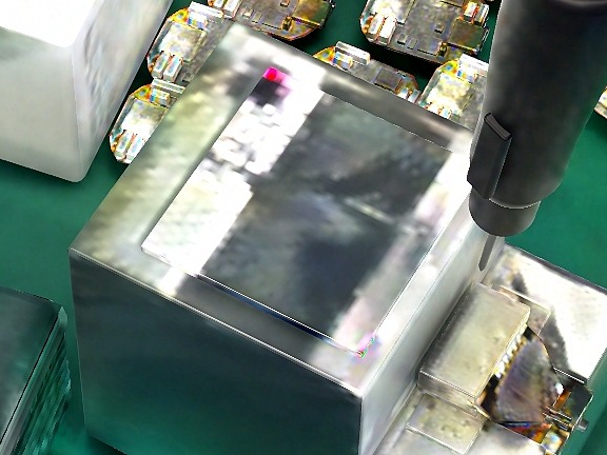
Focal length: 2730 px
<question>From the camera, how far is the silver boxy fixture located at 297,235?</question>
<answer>The camera is 1.073 m from the silver boxy fixture located at 297,235.</answer>
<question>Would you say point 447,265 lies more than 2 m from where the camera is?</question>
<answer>No</answer>
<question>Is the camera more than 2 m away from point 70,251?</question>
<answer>No</answer>
